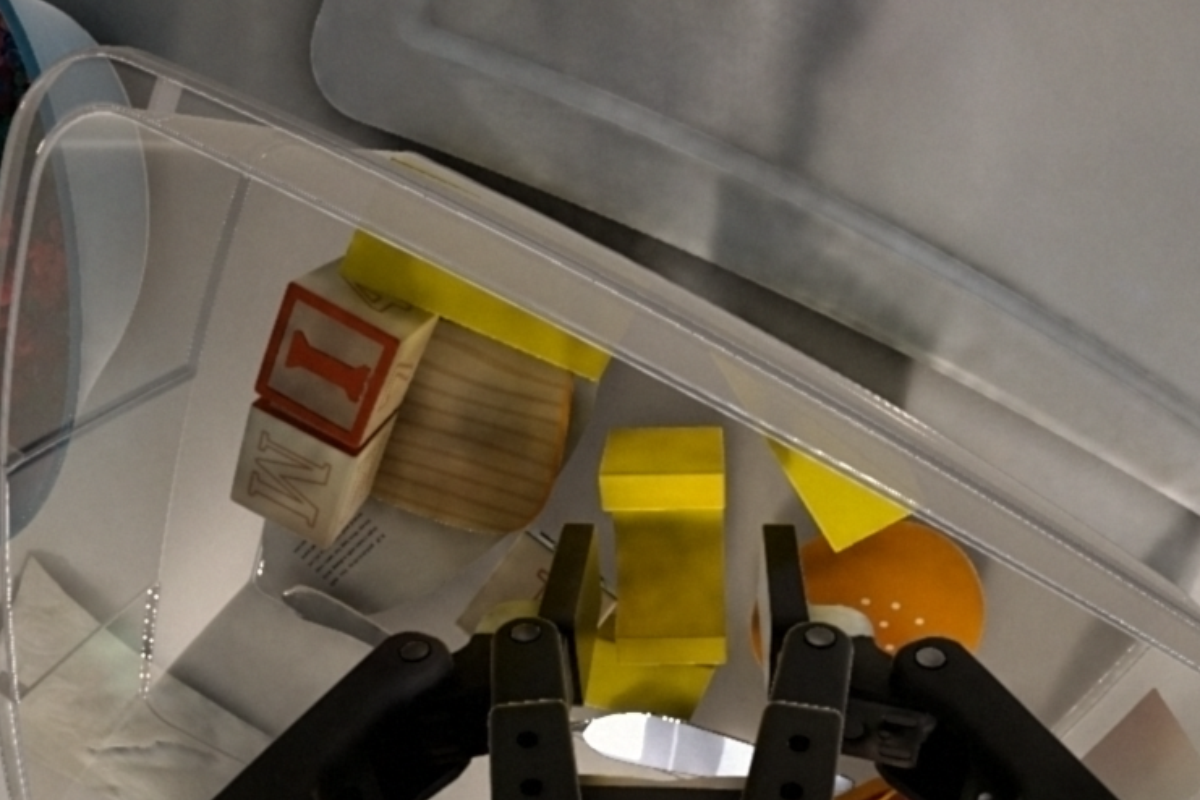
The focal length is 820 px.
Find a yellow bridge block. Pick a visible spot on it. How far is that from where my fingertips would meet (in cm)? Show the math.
Where the fingertips would meet: at (679, 557), depth ≈ 18.1 cm
Yellow bridge block: at (658, 569), depth ≈ 22.4 cm
Ahead = object depth - fingertip depth = 22.4 - 18.1 = 4.3 cm
Right of the fingertips ≈ -0.7 cm
Down from the fingertips ≈ 0.7 cm
Total distance = √(ahead² + right² + down²) = √(4.3² + (-0.7)² + 0.7²) = 4.4 cm
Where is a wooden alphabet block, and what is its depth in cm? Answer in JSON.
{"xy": [327, 336], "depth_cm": 16.4}
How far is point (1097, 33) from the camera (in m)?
0.160
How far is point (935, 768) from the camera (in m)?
0.136
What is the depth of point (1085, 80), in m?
0.166
